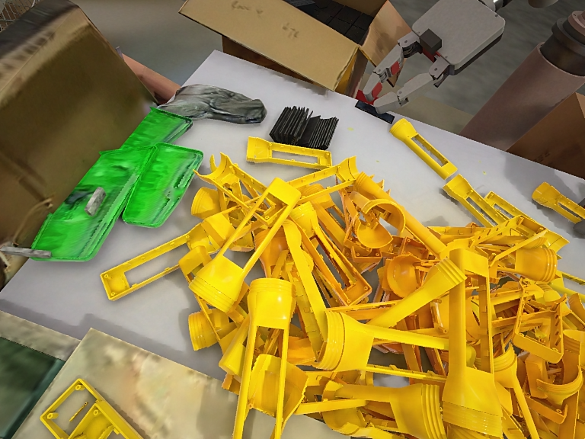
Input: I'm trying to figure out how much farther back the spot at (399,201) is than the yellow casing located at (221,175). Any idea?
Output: My estimate is 11.5 cm.
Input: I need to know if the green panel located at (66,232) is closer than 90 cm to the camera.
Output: yes
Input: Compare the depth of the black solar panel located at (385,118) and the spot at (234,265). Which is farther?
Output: the black solar panel located at (385,118)
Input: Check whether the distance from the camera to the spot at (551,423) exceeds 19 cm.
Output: yes
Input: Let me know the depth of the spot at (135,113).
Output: About 52.0 cm.
